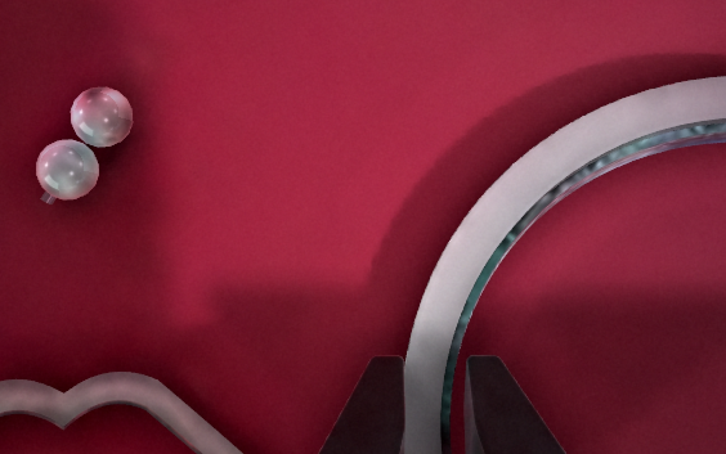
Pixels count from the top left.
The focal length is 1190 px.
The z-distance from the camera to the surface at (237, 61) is 168 millimetres.
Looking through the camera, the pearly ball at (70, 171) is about 160 millimetres away.
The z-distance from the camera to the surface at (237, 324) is 167 millimetres.
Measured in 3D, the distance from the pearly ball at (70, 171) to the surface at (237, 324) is 31 millimetres.
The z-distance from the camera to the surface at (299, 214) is 167 millimetres.
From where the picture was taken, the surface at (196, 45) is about 169 millimetres away.
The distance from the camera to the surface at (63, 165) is 160 millimetres.
